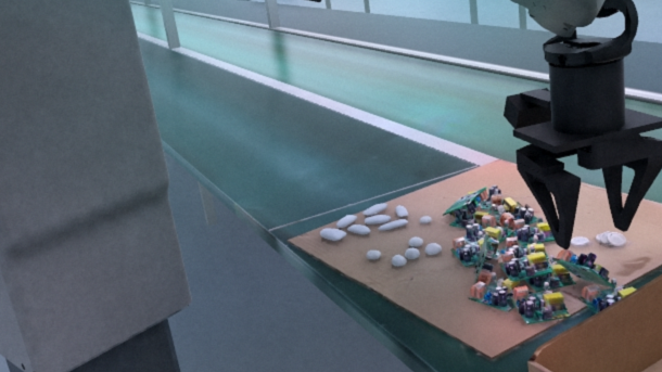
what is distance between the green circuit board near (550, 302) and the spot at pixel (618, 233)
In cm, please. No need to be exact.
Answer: 17
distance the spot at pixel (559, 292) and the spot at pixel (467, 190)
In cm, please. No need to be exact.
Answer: 34
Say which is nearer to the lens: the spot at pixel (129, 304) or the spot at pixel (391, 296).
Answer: spot at pixel (129, 304)
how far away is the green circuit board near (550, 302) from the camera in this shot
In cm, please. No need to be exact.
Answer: 71
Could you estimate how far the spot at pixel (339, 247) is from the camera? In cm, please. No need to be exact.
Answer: 92
